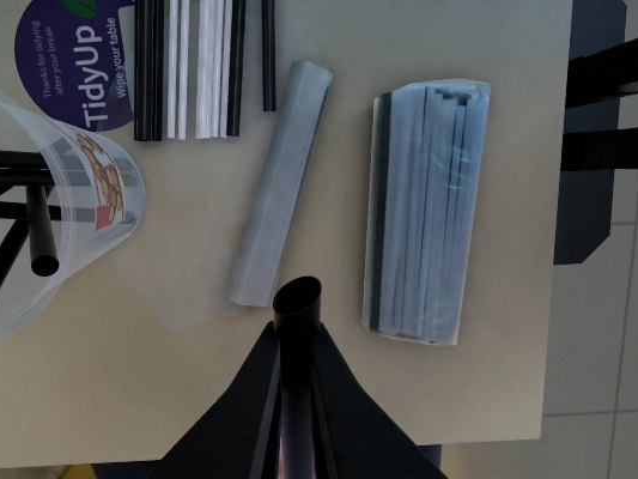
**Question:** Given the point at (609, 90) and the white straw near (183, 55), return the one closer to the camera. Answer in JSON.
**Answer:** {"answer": "white straw near (183, 55)"}

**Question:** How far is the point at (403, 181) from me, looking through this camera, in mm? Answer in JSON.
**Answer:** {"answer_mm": 334}

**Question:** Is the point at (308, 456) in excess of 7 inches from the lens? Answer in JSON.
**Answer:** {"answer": false}

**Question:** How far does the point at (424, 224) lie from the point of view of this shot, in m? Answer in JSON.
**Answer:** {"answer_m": 0.338}

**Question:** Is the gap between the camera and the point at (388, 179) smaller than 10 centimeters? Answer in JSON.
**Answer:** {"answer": false}

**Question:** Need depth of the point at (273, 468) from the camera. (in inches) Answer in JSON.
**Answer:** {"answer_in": 3.5}

